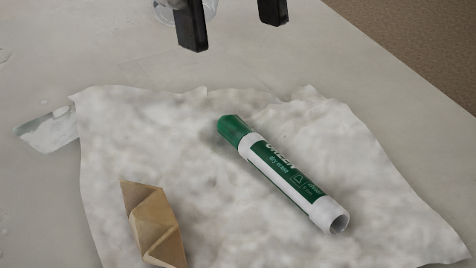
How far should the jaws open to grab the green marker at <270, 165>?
approximately 0.7 inches
